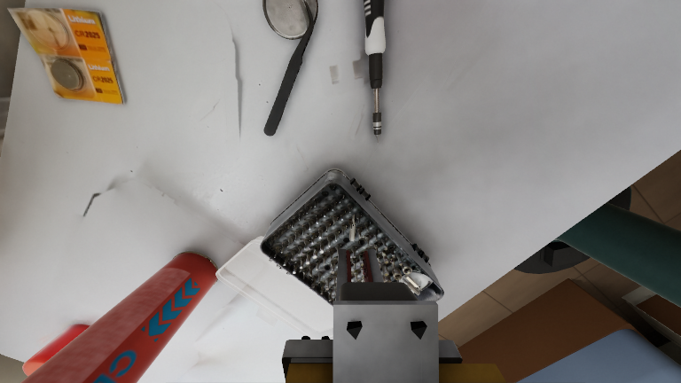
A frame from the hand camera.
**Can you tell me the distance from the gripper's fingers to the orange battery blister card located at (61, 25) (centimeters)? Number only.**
27.8

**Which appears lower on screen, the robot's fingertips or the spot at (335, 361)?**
the spot at (335, 361)

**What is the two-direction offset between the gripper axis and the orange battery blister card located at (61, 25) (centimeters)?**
left: 21.8, up: 15.9

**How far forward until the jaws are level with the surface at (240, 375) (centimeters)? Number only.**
6.9

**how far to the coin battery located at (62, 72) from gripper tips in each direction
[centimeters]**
left: 23.3, up: 12.8, forward: 6.8

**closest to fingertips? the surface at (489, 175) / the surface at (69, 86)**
surface at (489, 175)

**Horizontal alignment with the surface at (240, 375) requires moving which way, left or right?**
left

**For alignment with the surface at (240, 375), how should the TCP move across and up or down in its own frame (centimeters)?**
left: 17.3, down: 29.7

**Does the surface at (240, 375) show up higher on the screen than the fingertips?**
no

